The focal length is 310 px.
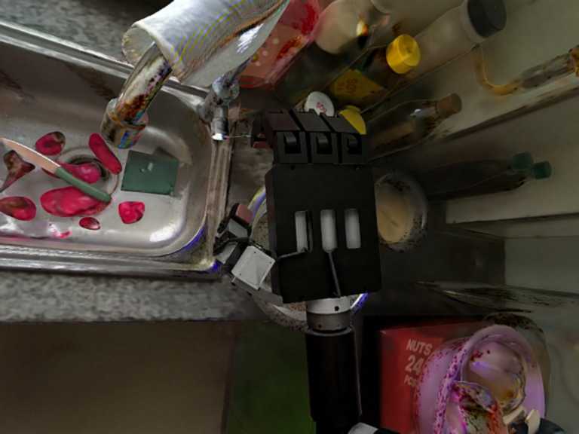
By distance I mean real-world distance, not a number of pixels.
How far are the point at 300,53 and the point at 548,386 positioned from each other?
934 mm

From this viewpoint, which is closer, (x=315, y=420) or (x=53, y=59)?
(x=315, y=420)

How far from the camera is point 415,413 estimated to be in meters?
0.619

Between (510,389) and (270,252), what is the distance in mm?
588

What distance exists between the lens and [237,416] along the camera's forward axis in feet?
3.397

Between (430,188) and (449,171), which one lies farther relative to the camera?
(430,188)

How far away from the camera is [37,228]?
1.851 feet

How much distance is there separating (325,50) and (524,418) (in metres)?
0.757

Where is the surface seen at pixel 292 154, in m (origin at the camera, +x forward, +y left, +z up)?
(0.294, -0.003, 0.060)

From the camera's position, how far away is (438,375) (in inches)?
23.06

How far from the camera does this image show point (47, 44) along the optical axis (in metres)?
0.467

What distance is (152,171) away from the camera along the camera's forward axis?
0.659 metres

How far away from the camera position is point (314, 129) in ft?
1.042

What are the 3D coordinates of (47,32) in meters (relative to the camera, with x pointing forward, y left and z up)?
(0.464, 0.363, 0.277)

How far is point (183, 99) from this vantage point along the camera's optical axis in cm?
55.6

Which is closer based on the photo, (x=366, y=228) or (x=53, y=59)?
(x=366, y=228)

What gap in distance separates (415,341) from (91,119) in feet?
2.663
